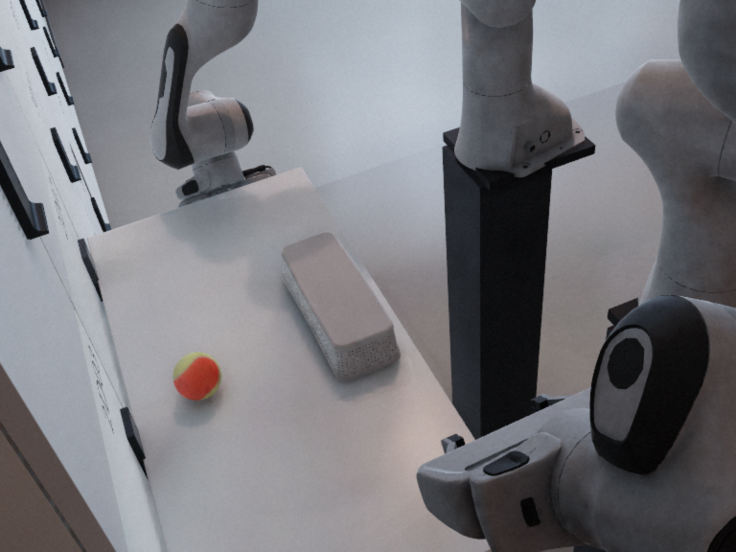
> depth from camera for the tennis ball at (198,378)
Roughly 1.09 m
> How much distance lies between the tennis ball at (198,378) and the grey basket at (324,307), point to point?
Roughly 0.20 m
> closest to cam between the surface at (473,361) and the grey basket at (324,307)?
The grey basket at (324,307)
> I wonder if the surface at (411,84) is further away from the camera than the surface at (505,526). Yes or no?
Yes
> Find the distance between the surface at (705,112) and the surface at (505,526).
Roughly 0.50 m
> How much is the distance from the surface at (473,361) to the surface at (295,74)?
Roughly 1.85 m
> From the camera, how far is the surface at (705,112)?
Roughly 0.86 m
